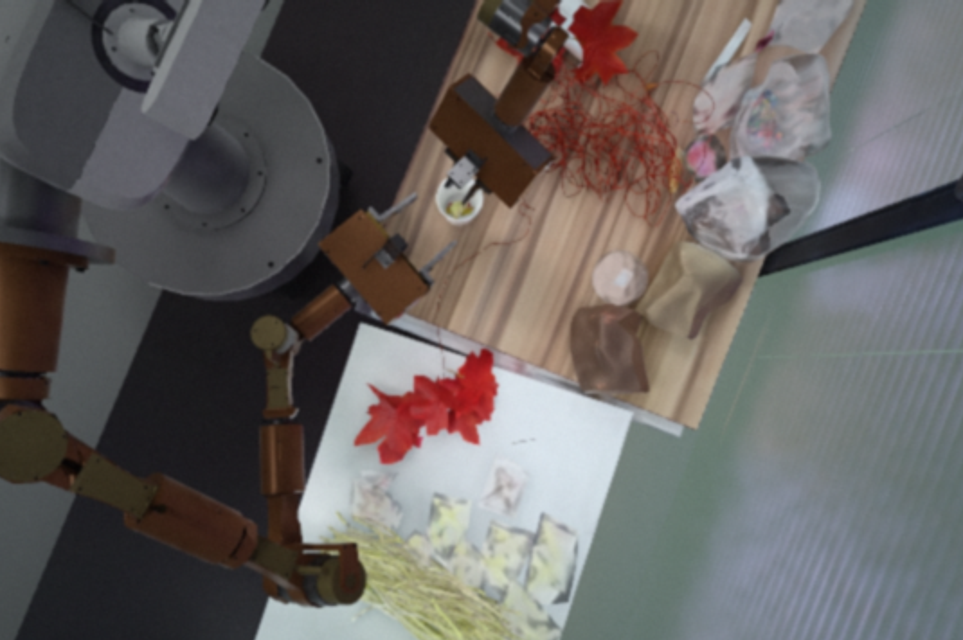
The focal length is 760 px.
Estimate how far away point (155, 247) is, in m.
1.623
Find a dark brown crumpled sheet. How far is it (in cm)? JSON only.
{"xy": [612, 367], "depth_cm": 117.6}
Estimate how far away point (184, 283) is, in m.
1.625
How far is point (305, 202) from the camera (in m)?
1.635
